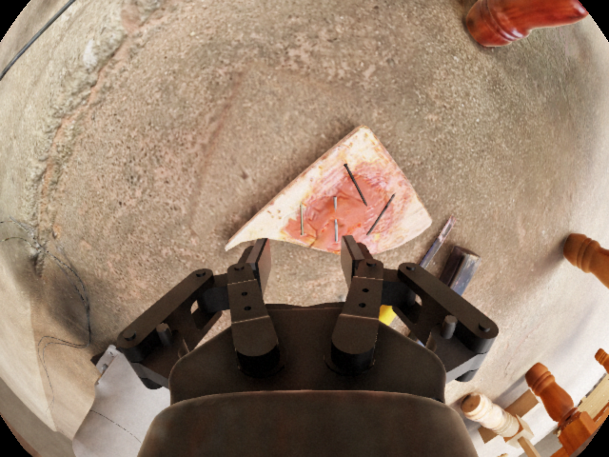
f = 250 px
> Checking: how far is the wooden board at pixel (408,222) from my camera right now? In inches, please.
9.7 in
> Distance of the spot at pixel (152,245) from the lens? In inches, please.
11.1 in
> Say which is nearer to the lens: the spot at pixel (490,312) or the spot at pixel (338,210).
the spot at pixel (338,210)
